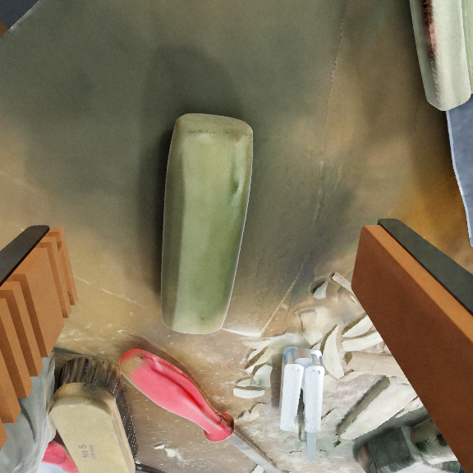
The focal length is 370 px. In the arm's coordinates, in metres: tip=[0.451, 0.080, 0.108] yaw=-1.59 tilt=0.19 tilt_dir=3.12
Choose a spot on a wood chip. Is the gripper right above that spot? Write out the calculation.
Wood chip: pixel (314, 334)
Where the gripper would land: (207, 99)
Offset right in the image: about 0.067 m
Offset up in the image: about -0.151 m
Image right, in the arm's axes = (cos(yaw), sin(yaw)) = (cos(-1.59), sin(-1.59)) = (-0.019, -1.000)
Image up, in the arm's axes = (-sin(yaw), cos(yaw)) = (1.000, -0.019)
Move = offset right * image right + offset up * image up = 0.067 * (-0.019, -1.000) + (-0.151) * (1.000, -0.019) = (-0.152, -0.064) m
New position = tip + move = (0.451, 0.080) + (-0.152, -0.064) = (0.299, 0.016) m
Distance to move = sqrt((-0.152)^2 + (-0.064)^2) = 0.165 m
Lined up (within 0.02 m)? 0.165 >= 0.02, so no
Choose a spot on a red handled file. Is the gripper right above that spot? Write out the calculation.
Red handled file: pixel (172, 383)
Where the gripper would land: (207, 99)
Offset right in the image: about -0.026 m
Offset up in the image: about -0.178 m
Image right, in the arm's axes = (cos(yaw), sin(yaw)) = (cos(-1.59), sin(-1.59)) = (-0.019, -1.000)
Image up, in the arm's axes = (-sin(yaw), cos(yaw)) = (1.000, -0.019)
Move = offset right * image right + offset up * image up = -0.026 * (-0.019, -1.000) + (-0.178) * (1.000, -0.019) = (-0.178, 0.029) m
New position = tip + move = (0.451, 0.080) + (-0.178, 0.029) = (0.273, 0.109) m
Distance to move = sqrt((-0.178)^2 + 0.029^2) = 0.180 m
Lined up (within 0.02 m)? 0.180 >= 0.02, so no
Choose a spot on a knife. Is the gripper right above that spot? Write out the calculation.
Knife: pixel (447, 31)
Where the gripper would land: (207, 99)
Offset right in the image: about 0.080 m
Offset up in the image: about 0.025 m
Image right, in the arm's axes = (cos(yaw), sin(yaw)) = (cos(-1.59), sin(-1.59)) = (-0.019, -1.000)
Image up, in the arm's axes = (-sin(yaw), cos(yaw)) = (1.000, -0.019)
Move = offset right * image right + offset up * image up = 0.080 * (-0.019, -1.000) + 0.025 * (1.000, -0.019) = (0.023, -0.080) m
New position = tip + move = (0.451, 0.080) + (0.023, -0.080) = (0.474, 0.000) m
Distance to move = sqrt(0.023^2 + (-0.080)^2) = 0.083 m
Lined up (within 0.02 m)? 0.083 >= 0.02, so no
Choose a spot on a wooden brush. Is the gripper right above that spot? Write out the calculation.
Wooden brush: pixel (90, 423)
Where the gripper would land: (207, 99)
Offset right in the image: about -0.081 m
Offset up in the image: about -0.200 m
Image right, in the arm's axes = (cos(yaw), sin(yaw)) = (cos(-1.59), sin(-1.59)) = (-0.019, -1.000)
Image up, in the arm's axes = (-sin(yaw), cos(yaw)) = (1.000, -0.019)
Move = offset right * image right + offset up * image up = -0.081 * (-0.019, -1.000) + (-0.200) * (1.000, -0.019) = (-0.198, 0.085) m
New position = tip + move = (0.451, 0.080) + (-0.198, 0.085) = (0.253, 0.165) m
Distance to move = sqrt((-0.198)^2 + 0.085^2) = 0.215 m
Lined up (within 0.02 m)? 0.215 >= 0.02, so no
